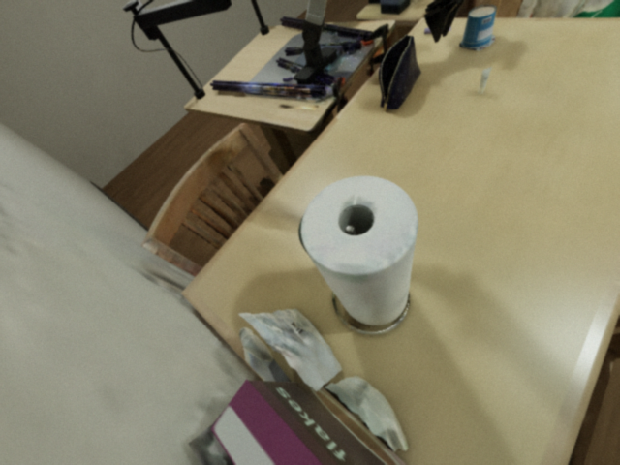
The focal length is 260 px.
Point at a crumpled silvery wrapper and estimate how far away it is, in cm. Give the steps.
Pixel: (308, 341)
Opposite edges: (269, 312), (332, 377)
Size in the image = √((332 − 269)² + (377 − 312)²) = 91 px
Physical size ≈ 14.8 cm
Depth = focal length × physical size / size in the image = 260 × 14.8 / 91 = 42.3 cm
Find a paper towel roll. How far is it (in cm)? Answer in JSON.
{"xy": [375, 294], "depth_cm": 33.0}
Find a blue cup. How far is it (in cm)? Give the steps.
Pixel: (483, 29)
Opposite edges: (465, 26), (492, 28)
Size in the image = √((492 − 465)² + (28 − 26)²) = 27 px
Physical size ≈ 7.8 cm
Depth = focal length × physical size / size in the image = 260 × 7.8 / 27 = 75.1 cm
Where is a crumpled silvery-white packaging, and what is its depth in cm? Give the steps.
Pixel: (385, 425)
Opposite edges: (342, 379), (406, 442)
Size in the image = √((406 − 342)² + (442 − 379)²) = 90 px
Physical size ≈ 13.2 cm
Depth = focal length × physical size / size in the image = 260 × 13.2 / 90 = 38.1 cm
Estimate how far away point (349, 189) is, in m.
0.33
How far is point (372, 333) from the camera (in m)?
0.49
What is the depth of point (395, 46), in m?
0.75
